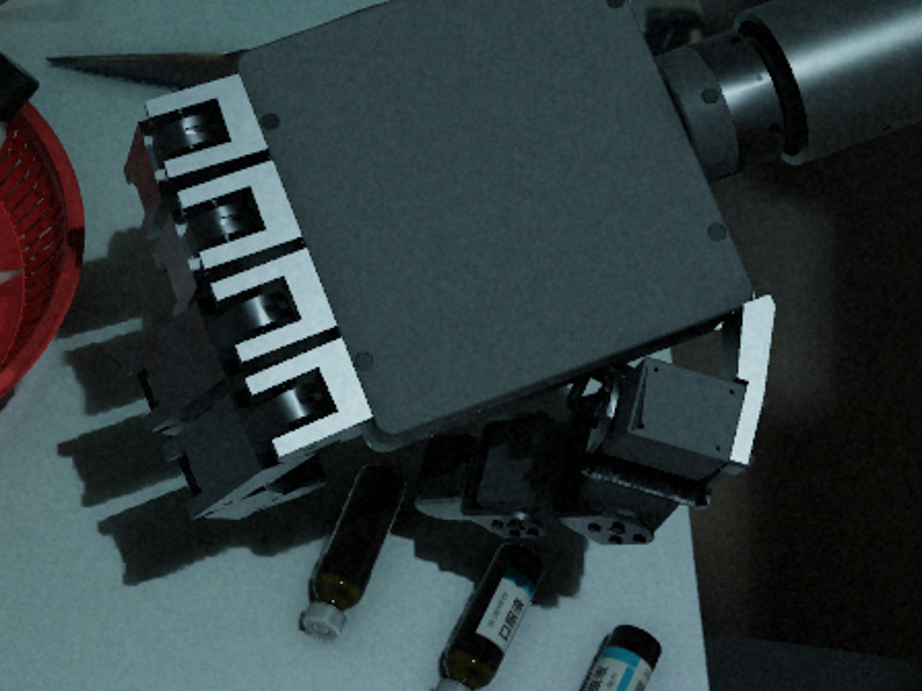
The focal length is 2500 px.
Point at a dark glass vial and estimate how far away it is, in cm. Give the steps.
Pixel: (366, 547)
Edges: (331, 604), (387, 468)
Size in pixels = √((387 - 331)² + (604 - 468)²) = 147 px
Physical size ≈ 5.3 cm
Distance = focal length · physical size / size in pixels = 2500 · 5.3 / 147 = 90.1 cm
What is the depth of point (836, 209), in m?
1.927
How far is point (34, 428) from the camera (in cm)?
89.7
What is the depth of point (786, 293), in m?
1.884
